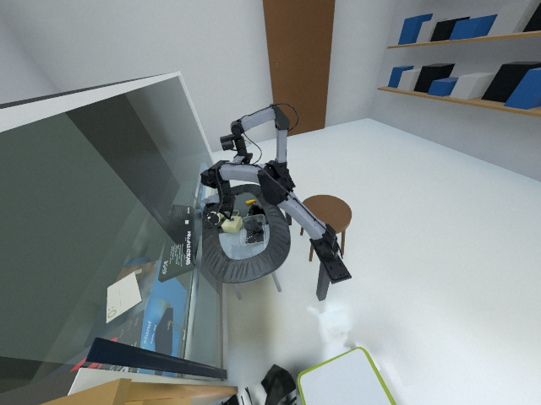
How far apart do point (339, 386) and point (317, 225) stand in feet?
1.902

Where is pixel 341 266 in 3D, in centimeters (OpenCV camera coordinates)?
(27.8, 25.1, 65.7)

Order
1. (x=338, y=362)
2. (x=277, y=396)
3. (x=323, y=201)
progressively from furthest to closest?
(x=323, y=201) > (x=277, y=396) > (x=338, y=362)

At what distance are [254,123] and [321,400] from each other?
116.5 cm

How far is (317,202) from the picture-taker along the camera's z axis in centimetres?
111.9

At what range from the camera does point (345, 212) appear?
1021mm

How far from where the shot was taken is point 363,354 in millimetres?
645

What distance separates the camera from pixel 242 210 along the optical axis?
3.307 ft

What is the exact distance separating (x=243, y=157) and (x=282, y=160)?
24.2 cm

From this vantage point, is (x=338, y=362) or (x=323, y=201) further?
(x=323, y=201)

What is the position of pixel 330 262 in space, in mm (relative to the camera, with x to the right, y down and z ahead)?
(241, 241, 667)

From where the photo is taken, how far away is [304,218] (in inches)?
22.83

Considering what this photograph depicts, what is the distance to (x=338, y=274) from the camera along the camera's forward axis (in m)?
0.629

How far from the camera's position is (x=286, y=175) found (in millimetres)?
1111

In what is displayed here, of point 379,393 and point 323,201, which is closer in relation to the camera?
point 379,393

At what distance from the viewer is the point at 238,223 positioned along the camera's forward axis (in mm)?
871

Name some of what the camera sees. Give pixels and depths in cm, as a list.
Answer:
- clear plastic tray (243, 234): 83.5 cm

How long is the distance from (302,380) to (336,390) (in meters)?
0.121
